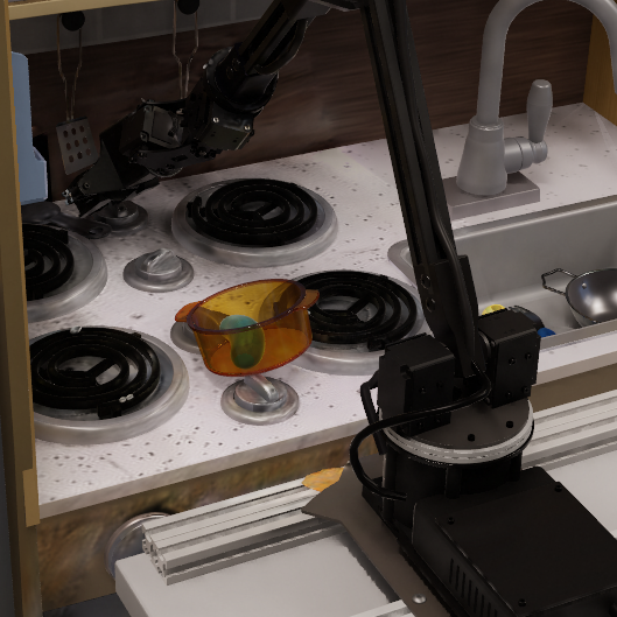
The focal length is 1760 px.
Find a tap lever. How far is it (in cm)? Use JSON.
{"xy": [539, 95], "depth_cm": 148.3}
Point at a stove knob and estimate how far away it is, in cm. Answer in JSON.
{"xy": [163, 270], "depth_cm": 135.4}
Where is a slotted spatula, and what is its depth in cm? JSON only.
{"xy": [72, 152], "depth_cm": 137.8}
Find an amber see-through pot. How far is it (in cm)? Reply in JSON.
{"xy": [284, 299], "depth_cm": 127.3}
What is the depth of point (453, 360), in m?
1.02
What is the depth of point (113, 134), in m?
1.32
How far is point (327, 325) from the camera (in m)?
1.29
